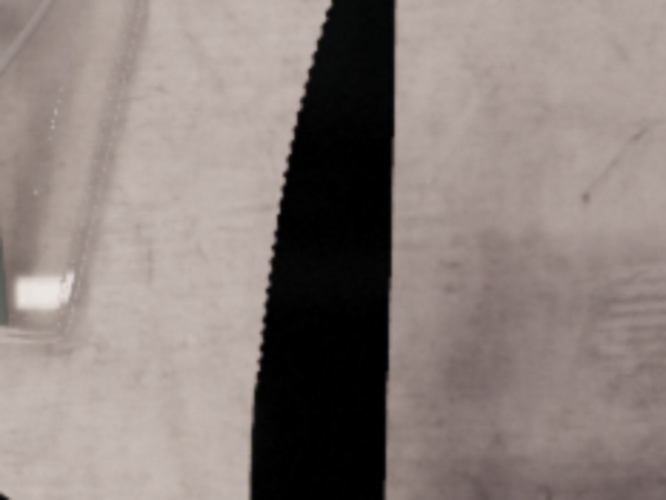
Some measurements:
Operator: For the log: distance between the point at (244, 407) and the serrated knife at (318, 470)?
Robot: It's about 7.8 cm.
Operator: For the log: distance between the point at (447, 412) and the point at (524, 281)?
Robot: It's about 3.5 cm.
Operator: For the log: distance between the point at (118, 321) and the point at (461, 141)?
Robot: It's about 9.1 cm.
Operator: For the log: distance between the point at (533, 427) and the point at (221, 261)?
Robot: It's about 8.1 cm.
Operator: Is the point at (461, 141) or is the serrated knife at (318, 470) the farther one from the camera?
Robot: The more distant is the point at (461, 141).
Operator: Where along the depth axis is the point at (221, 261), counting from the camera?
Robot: 19.1 cm or so.
